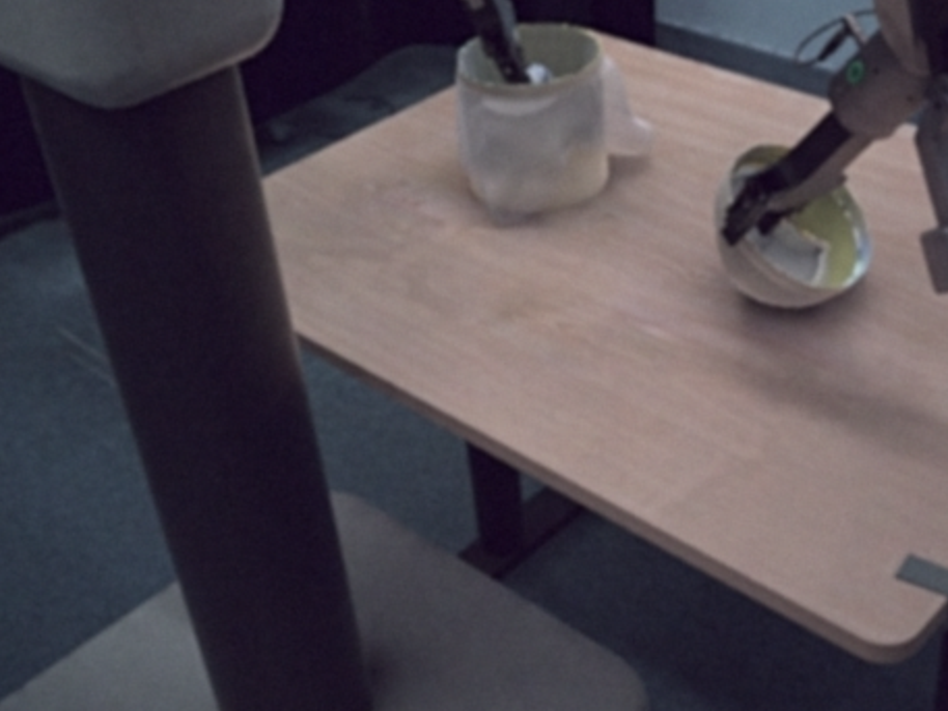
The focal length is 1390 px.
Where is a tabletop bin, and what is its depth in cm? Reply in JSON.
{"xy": [534, 146], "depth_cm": 120.4}
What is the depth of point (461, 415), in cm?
102.2
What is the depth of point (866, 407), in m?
1.007
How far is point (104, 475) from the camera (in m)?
1.908
